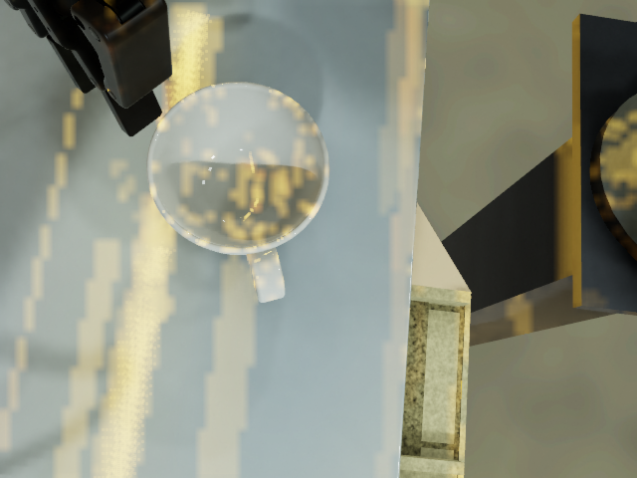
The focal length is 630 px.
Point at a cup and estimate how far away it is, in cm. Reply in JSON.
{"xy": [267, 146], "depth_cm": 42.3}
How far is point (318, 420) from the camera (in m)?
0.403
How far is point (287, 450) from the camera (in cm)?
39.7
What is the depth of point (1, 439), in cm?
38.0
